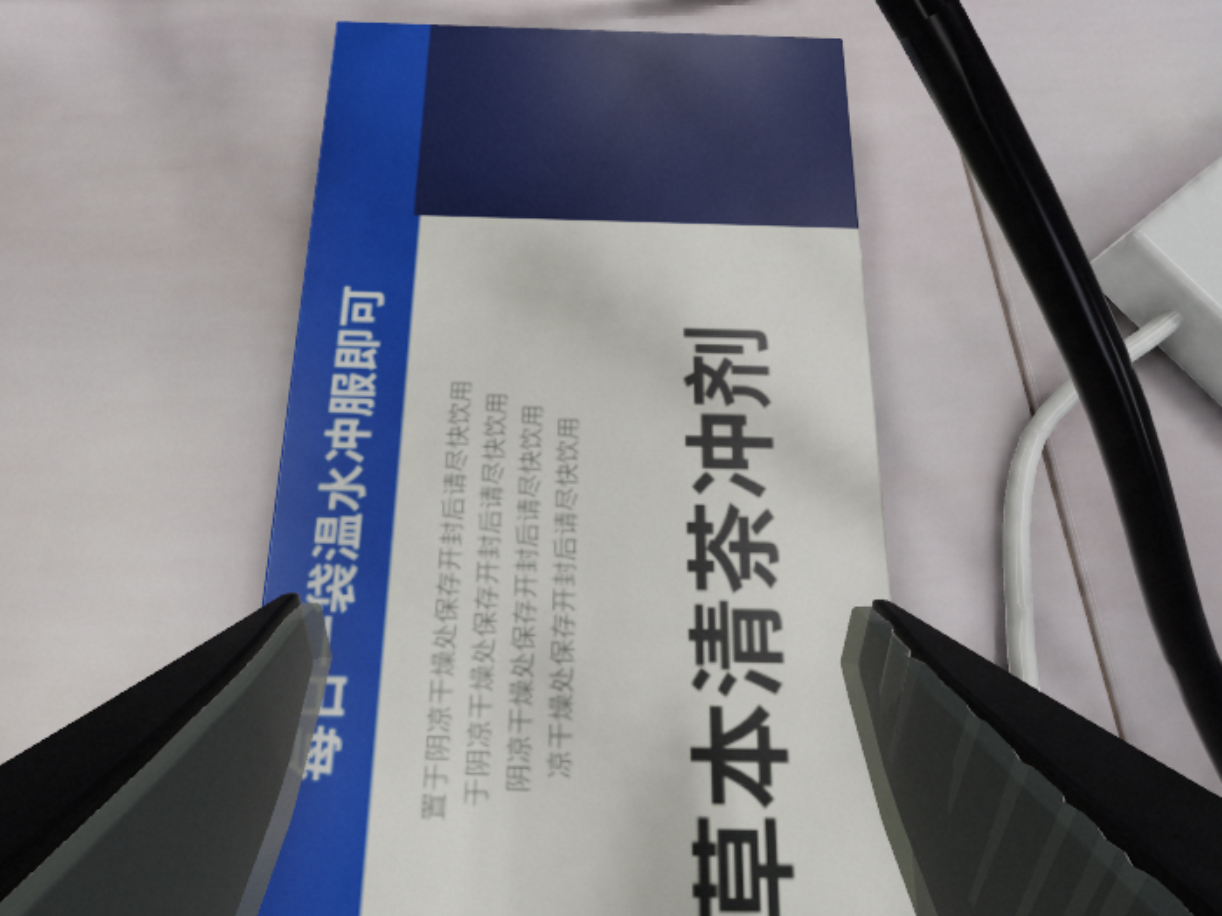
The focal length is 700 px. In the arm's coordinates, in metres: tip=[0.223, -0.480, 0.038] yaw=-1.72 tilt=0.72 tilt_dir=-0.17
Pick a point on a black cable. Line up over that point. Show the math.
Black cable: pixel (1159, 544)
Spot straight below the gripper: (581, 645)
Error right in the picture ≈ 0.074 m
Error up in the picture ≈ 0.012 m
Picture right, in the arm's axes = (cos(yaw), sin(yaw)) = (cos(-1.72), sin(-1.72)) = (-0.149, -0.989)
Picture up, in the arm's axes = (-sin(yaw), cos(yaw)) = (0.989, -0.149)
Move = error right × picture right + error up × picture up = 0.074 × (-0.149, -0.989) + 0.012 × (0.989, -0.149) = (0.001, -0.075) m
Target = tip + move = (0.223, -0.480) + (0.001, -0.075) = (0.224, -0.555) m
Length of the move = √(0.001² + (-0.075)²) = 0.075 m
Lined up already (within 0.02 m)? 0.075 ≥ 0.02, so no
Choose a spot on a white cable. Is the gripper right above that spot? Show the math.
White cable: pixel (1027, 665)
Spot straight below the gripper: (581, 645)
Error right in the picture ≈ 0.079 m
Error up in the picture ≈ -0.003 m
Picture right, in the arm's axes = (cos(yaw), sin(yaw)) = (cos(-1.72), sin(-1.72)) = (-0.149, -0.989)
Picture up, in the arm's axes = (-sin(yaw), cos(yaw)) = (0.989, -0.149)
Move = error right × picture right + error up × picture up = 0.079 × (-0.149, -0.989) + (-0.003) × (0.989, -0.149) = (-0.015, -0.078) m
Target = tip + move = (0.223, -0.480) + (-0.015, -0.078) = (0.208, -0.558) m
Length of the move = √((-0.015)² + (-0.078)²) = 0.079 m
Lined up (within 0.02 m)? 0.079 ≥ 0.02, so no
